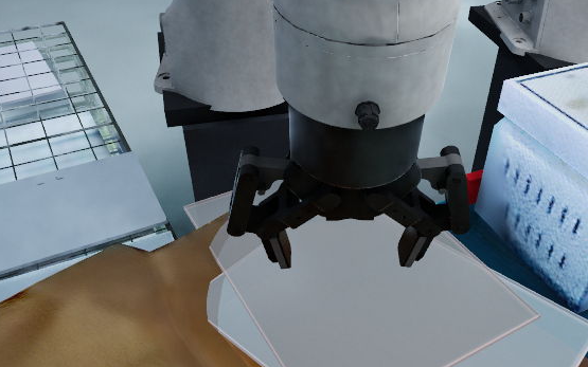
### Estimate the true distance between the spot at (566,7) and the wire rack located at (60,104). I need it in mm.
The real-world distance between the spot at (566,7) and the wire rack located at (60,104) is approximately 855 millimetres.

### Is the wire rack located at (60,104) nearer to the point the photo was taken from than the spot at (213,92)? True or false?
false

### By how much does the camera's distance to the spot at (271,89) exceed its distance to the spot at (345,118) in mm?
Subtracting the depth of the spot at (345,118) from that of the spot at (271,89) gives 337 millimetres.

### Looking at this photo, what's the depth of the spot at (25,104) in mm?
In this image, the depth of the spot at (25,104) is roughly 1078 millimetres.

### What is the direct line distance between the spot at (213,92) and the spot at (345,118) in mm?
The distance from the spot at (213,92) to the spot at (345,118) is 353 millimetres.

